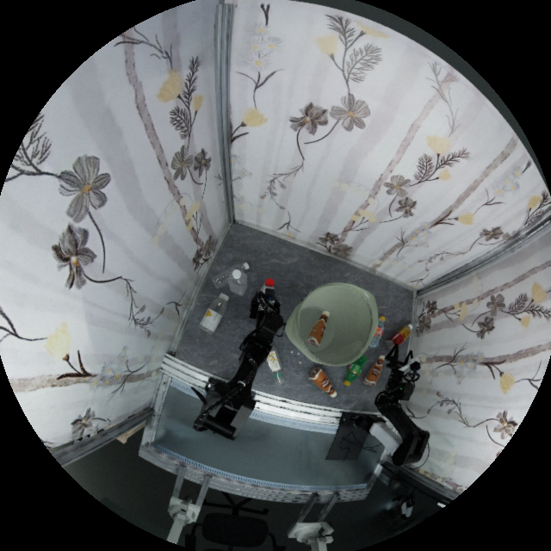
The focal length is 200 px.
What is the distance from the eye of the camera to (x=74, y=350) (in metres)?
0.235

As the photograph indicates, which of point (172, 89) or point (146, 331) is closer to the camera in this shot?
point (172, 89)

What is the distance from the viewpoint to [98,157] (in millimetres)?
190

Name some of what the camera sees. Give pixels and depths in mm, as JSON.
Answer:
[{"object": "clear plastic bottle", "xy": [276, 365], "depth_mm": 718}, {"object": "green container", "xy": [355, 330], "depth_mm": 675}, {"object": "drink container", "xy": [218, 304], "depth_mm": 763}, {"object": "brown plastic bottle", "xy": [320, 379], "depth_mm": 710}]

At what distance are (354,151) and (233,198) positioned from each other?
567 mm

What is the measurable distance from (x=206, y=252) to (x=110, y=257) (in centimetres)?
56.2

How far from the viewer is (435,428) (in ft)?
1.608

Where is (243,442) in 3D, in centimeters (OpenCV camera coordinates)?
(-13.7, 70.8, 62.3)

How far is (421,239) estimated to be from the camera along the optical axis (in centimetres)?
69.6

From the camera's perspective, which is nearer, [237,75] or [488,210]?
[237,75]

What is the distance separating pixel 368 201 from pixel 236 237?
624 millimetres

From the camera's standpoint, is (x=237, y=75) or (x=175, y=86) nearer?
(x=175, y=86)

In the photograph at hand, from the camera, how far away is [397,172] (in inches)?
19.23

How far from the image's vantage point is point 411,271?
915mm

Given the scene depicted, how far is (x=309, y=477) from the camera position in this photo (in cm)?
57.3

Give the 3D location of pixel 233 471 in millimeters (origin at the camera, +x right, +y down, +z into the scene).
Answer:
(-186, 873, 556)

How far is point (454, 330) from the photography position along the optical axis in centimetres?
65.5

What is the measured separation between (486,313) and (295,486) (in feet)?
3.853
